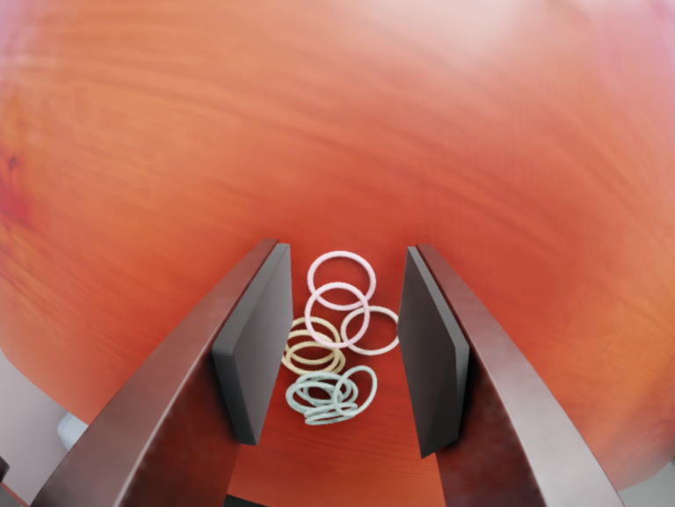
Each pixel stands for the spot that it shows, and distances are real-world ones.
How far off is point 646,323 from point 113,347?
27.0 cm

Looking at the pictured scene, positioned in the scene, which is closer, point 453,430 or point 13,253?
point 453,430

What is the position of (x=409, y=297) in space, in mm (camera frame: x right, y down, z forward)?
(16, 10, 66)

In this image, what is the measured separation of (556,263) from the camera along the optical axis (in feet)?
0.29

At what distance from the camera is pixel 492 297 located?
0.307 ft

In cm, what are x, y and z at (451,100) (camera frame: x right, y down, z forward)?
(3.1, -4.2, 7.2)

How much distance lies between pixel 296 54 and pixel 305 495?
227 millimetres

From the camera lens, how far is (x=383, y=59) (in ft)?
0.23

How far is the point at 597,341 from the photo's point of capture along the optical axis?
3.98 inches

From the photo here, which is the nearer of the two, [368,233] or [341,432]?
[368,233]

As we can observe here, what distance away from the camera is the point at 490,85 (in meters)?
0.07

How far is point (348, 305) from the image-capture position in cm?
9.4

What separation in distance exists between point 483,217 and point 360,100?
0.05 metres

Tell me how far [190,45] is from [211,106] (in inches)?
0.86

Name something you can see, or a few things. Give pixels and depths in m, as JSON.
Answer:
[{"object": "light blue hair tie", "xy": [338, 411], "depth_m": 0.096}, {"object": "pink hair tie", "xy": [330, 285], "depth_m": 0.089}]

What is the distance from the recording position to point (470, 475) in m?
0.03

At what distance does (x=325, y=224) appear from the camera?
87 millimetres

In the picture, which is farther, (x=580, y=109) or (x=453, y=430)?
(x=580, y=109)
